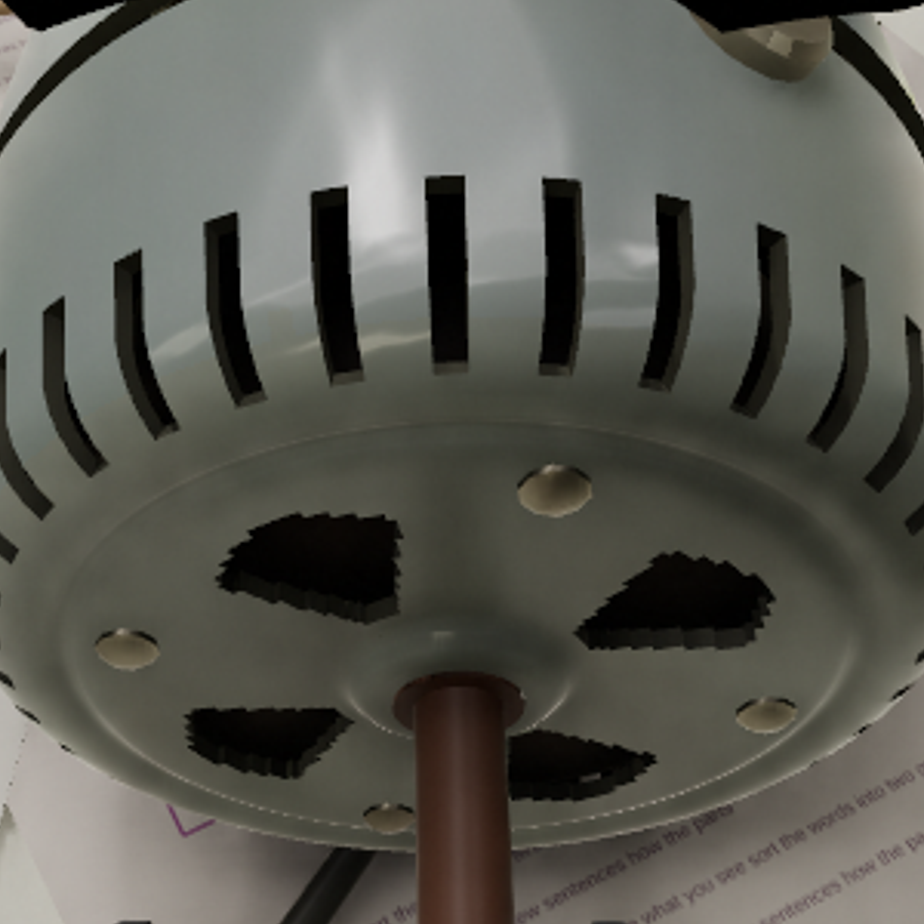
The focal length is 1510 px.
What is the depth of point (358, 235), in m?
0.105
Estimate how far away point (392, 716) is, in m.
0.138
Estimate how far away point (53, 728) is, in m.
0.147
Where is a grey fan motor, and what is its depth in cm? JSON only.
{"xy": [697, 494], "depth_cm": 11.4}
